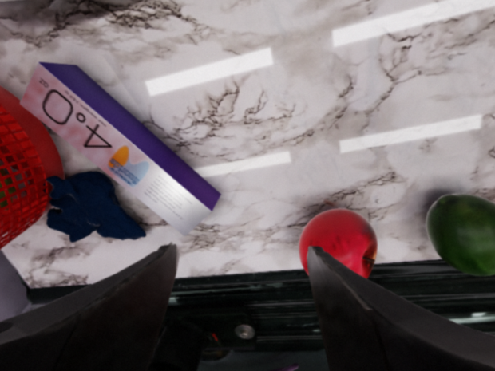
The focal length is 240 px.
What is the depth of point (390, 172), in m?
0.24
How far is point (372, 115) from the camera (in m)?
0.22
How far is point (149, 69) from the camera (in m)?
0.22
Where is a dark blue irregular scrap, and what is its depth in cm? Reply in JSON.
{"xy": [97, 208], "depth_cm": 27.3}
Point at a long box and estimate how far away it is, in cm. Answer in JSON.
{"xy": [74, 98], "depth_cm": 20.2}
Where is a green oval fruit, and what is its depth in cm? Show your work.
Position in the image: (491, 243)
Edge pixels: (456, 268), (490, 200)
Apparent size = sqrt((490 - 456)^2 + (268 - 200)^2) = 76 px
True size ≈ 6.7 cm
Depth = focal length * true size / apparent size = 240 * 6.7 / 76 = 21.2 cm
